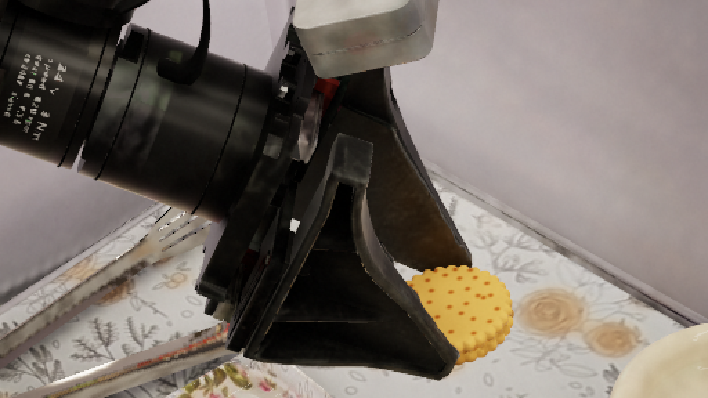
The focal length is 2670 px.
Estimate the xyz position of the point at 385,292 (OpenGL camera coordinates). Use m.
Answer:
(0.011, -0.033, -0.947)

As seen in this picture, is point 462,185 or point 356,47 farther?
point 462,185

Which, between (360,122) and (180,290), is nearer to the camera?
(360,122)

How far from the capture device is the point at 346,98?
0.978 metres

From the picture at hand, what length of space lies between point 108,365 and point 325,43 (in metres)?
0.585

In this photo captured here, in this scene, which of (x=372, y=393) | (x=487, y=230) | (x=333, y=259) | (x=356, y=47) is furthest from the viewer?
(x=487, y=230)

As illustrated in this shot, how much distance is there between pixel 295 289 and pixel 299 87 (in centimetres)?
8.0

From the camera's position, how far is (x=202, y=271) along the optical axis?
3.132ft

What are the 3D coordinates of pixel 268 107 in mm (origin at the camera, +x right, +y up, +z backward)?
(-30, 32, -935)

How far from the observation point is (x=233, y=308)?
0.953 meters

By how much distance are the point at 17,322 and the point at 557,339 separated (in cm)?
30.7

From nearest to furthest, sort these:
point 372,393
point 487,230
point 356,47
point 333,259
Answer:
point 356,47
point 333,259
point 372,393
point 487,230

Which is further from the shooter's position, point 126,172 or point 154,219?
point 154,219

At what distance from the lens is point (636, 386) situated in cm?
105.6

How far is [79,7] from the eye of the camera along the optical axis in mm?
911

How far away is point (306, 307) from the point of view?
955 mm

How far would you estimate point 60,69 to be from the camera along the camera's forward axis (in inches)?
36.16

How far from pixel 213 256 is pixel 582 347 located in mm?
535

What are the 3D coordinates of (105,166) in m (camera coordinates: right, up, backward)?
(-0.087, 0.011, -0.935)

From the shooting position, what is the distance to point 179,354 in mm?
1444

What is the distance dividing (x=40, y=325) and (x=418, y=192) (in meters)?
0.530

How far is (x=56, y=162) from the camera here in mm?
941

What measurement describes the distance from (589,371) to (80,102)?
0.572m
